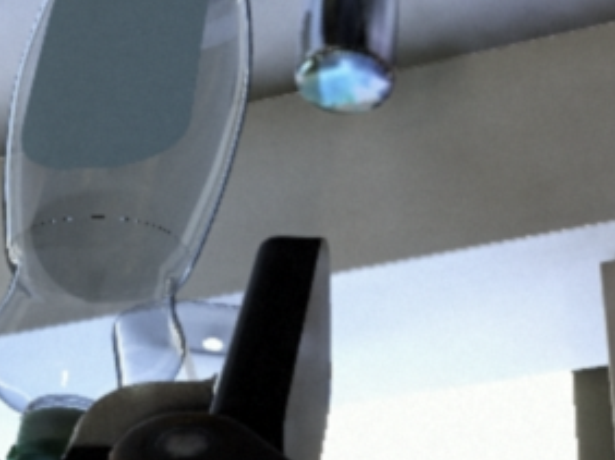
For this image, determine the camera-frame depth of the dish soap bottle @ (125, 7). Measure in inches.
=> Approx. 21.3 in.
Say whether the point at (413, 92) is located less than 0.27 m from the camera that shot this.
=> No.
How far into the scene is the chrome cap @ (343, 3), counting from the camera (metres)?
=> Approx. 0.542 m.
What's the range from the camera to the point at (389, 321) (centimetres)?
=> Approx. 59.5 cm.
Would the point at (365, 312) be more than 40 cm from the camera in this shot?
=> Yes.
